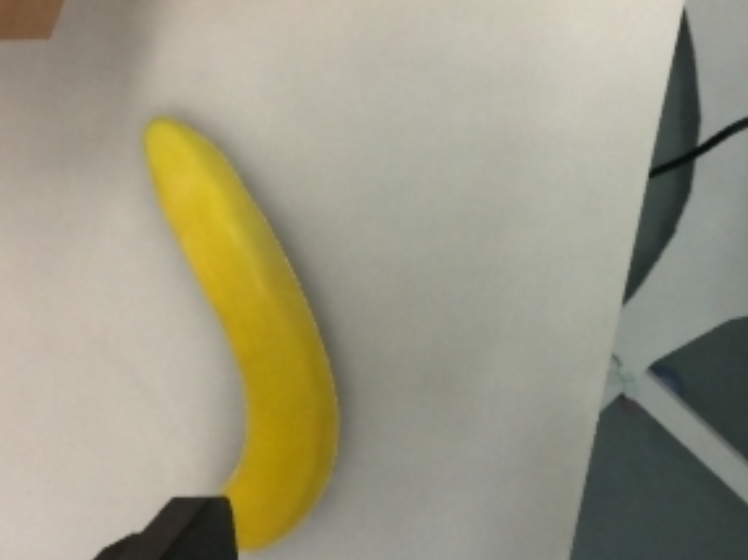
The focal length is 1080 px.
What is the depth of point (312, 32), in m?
0.438
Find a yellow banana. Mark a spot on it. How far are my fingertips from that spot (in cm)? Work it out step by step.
Where the fingertips would meet: at (545, 536), depth ≈ 15.4 cm
Yellow banana: at (200, 213), depth ≈ 42.7 cm
Forward = object depth - fingertip depth = 42.7 - 15.4 = 27.3 cm
Right of the fingertips ≈ -12.8 cm
Down from the fingertips ≈ -8.4 cm
Distance = sqrt(forward^2 + right^2 + down^2) = sqrt(27.3^2 + (-12.8)^2 + (-8.4)^2) = 31.3 cm
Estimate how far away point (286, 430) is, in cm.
44.6
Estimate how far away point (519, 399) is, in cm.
47.6
